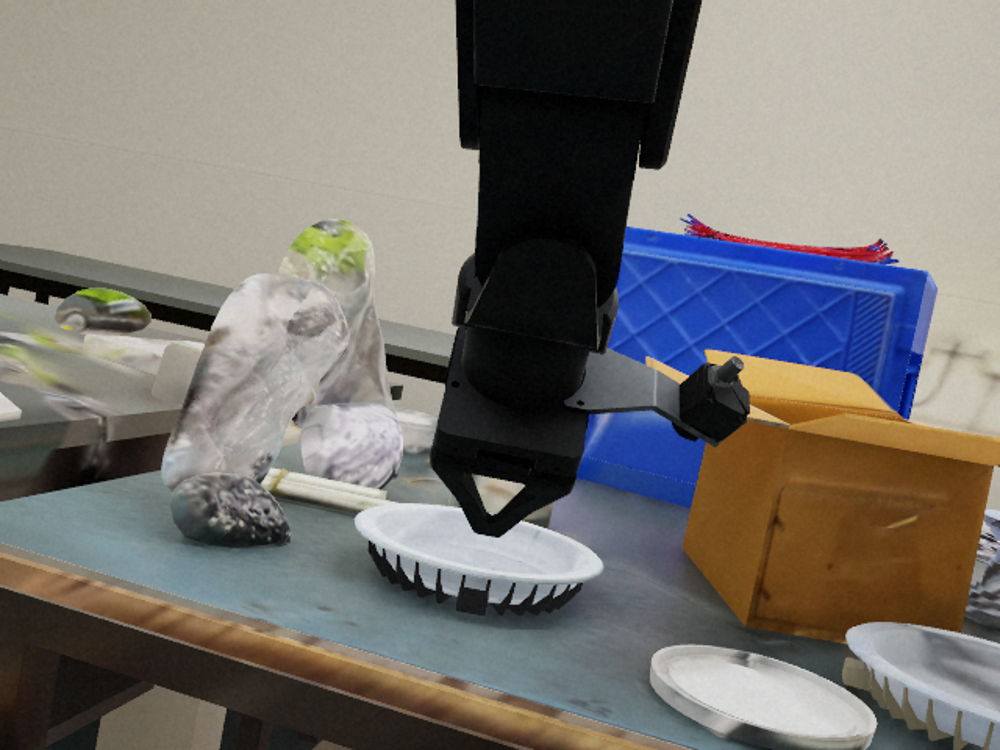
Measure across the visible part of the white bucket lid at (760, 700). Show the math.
Real size ≈ 11.9 cm
Opposite edges: (651, 664), (871, 737)
Apparent size = √((871 − 651)² + (737 − 664)²) = 232 px
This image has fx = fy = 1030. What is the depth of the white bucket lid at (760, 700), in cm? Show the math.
Distance from the camera = focal length × real size ÷ apparent size = 1030 × 11.9 ÷ 232 = 52.8 cm
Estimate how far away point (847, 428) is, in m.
0.652
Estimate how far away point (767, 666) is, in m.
0.605
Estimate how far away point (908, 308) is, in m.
1.020
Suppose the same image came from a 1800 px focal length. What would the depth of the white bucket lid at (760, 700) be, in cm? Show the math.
Distance from the camera = focal length × real size ÷ apparent size = 1800 × 11.9 ÷ 232 = 92.3 cm
